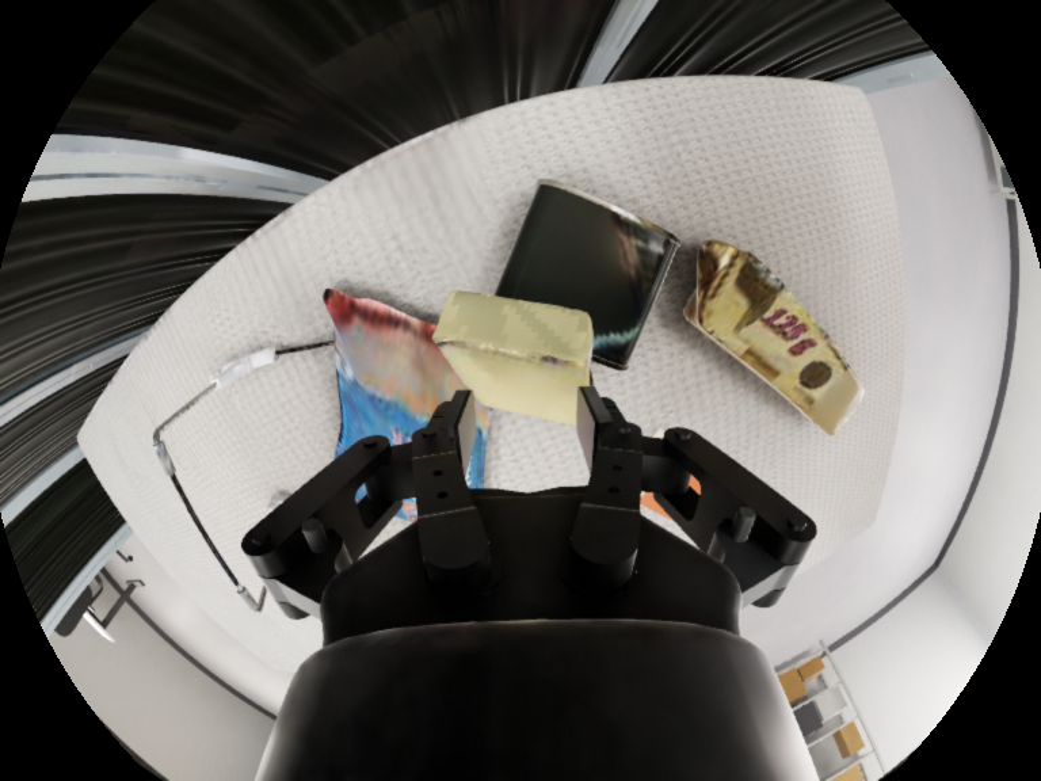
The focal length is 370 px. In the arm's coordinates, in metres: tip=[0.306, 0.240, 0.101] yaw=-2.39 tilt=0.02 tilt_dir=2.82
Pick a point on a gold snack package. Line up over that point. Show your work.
Gold snack package: pixel (822, 392)
Going straight down, the gripper lands at: (524, 384)
Error right in the picture ≈ 0.238 m
Error up in the picture ≈ -0.027 m
Picture right, in the arm's axes = (cos(yaw), sin(yaw)) = (cos(-2.39), sin(-2.39)) = (-0.731, -0.683)
Picture up, in the arm's axes = (-sin(yaw), cos(yaw)) = (0.683, -0.731)
Move = error right × picture right + error up × picture up = 0.238 × (-0.731, -0.683) + (-0.027) × (0.683, -0.731) = (-0.192, -0.143) m
Goal = tip + move = (0.306, 0.240) + (-0.192, -0.143) = (0.114, 0.097) m
Distance to move = √((-0.192)² + (-0.143)²) = 0.239 m
Already lined up (within 0.02 m)? 0.239 ≥ 0.02, so no
